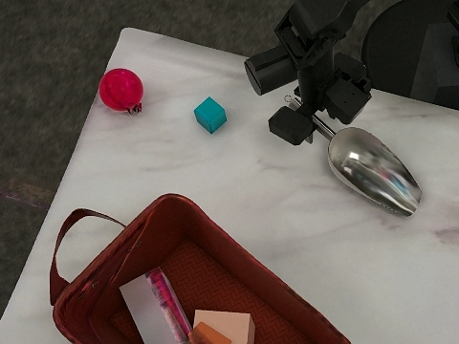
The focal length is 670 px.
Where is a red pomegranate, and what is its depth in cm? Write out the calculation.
Position in the image: (122, 81)
Opposite edges: (98, 87), (143, 93)
Apparent span = √((143 - 98)² + (93 - 87)²) = 45 px
Physical span ≈ 7.9 cm
Depth = focal length · physical span / apparent span = 670 · 7.9 / 45 = 117.6 cm
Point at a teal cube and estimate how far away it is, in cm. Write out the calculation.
Position in the image: (207, 109)
Opposite edges: (199, 104), (221, 126)
Apparent span = √((221 - 199)² + (126 - 104)²) = 31 px
Physical span ≈ 5.5 cm
Depth = focal length · physical span / apparent span = 670 · 5.5 / 31 = 118.9 cm
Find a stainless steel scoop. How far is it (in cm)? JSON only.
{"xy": [376, 173], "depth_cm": 114.7}
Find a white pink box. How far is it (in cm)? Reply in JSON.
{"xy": [153, 322], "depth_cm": 98.9}
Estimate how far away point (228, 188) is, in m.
1.16
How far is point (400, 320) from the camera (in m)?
1.04
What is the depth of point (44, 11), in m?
2.27
